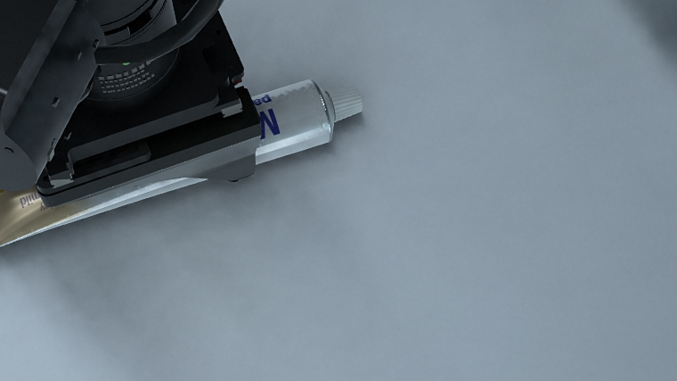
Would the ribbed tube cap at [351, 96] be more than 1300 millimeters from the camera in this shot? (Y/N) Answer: N
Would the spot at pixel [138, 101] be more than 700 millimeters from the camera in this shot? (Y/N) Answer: N
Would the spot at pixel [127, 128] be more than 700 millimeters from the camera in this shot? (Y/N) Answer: N
